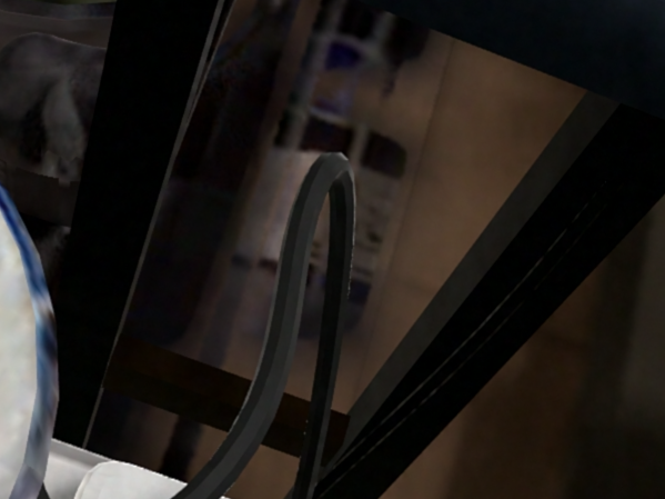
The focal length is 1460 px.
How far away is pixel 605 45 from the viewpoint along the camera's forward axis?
406 millimetres

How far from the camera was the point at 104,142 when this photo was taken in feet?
1.928

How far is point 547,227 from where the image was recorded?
21.93 inches

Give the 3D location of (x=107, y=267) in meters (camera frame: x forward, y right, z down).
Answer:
(0.681, -0.106, 0.008)

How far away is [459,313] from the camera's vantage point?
0.631 meters

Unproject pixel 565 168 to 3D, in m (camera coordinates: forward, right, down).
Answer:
(0.527, 0.083, -0.029)

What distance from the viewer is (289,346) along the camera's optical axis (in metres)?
0.283

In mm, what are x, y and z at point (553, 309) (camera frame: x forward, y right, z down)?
(608, 91, 25)

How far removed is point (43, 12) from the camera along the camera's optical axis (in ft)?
3.443

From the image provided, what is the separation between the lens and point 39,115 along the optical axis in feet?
3.361

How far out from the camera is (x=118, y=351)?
79.7 cm

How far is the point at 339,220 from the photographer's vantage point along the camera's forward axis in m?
0.347
